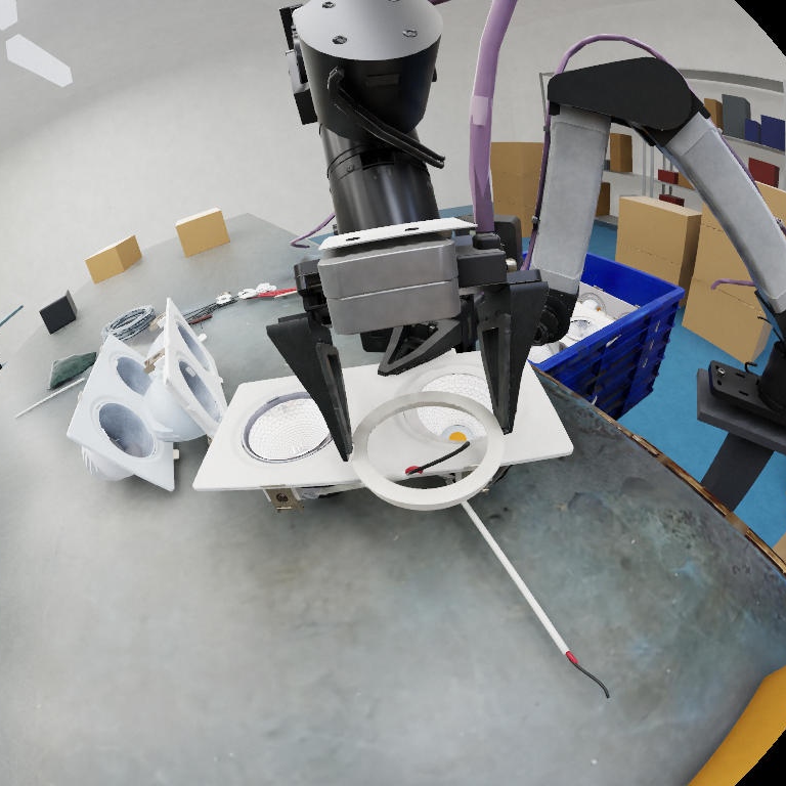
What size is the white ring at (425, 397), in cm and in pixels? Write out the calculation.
True span ~ 8.1 cm
Opposite edges: (354, 450), (504, 450)
Span in pixels = 504 - 354 = 150 px
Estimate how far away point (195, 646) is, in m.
0.238
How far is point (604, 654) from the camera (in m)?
0.177
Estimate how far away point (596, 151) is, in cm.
23.1
